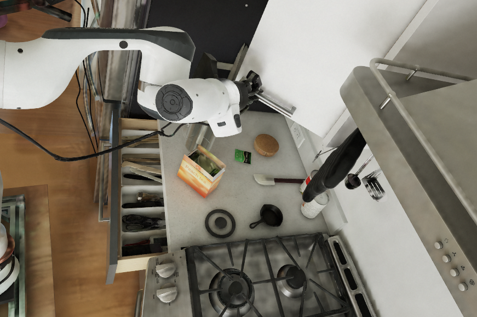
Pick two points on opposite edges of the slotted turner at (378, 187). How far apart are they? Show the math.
Actual size ~ 9.5 cm
Edge pixels: (370, 173), (386, 201)
Apparent size = sqrt((386 - 370)**2 + (201 - 173)**2) = 32 px
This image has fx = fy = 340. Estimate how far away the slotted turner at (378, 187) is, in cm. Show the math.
Depth = focal length * actual size / apparent size = 340 * 9.5 / 32 = 100.9 cm
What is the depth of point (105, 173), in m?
1.794
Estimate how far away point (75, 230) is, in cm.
185.9
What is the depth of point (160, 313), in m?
0.955
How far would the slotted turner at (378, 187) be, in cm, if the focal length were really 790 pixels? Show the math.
Depth = focal length * actual size / apparent size = 790 * 9.5 / 32 = 234.5 cm
